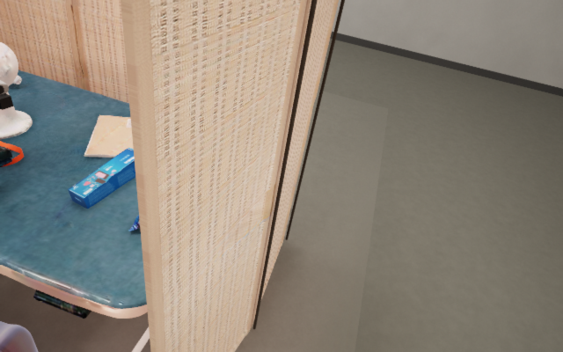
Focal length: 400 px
Is the distance from the camera to the blue box at (x=107, y=179) smaller than the distance from the camera to the spot at (x=114, y=117)? Answer in JSON.
Answer:
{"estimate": true}
Would you say the spot at (x=303, y=52) lies more than 1500 mm from where the camera is? Answer in JSON.
Answer:
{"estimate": false}
Let me know the depth of the spot at (x=1, y=127). Give it in mm. Answer in JSON.
Answer:
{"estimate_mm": 1161}
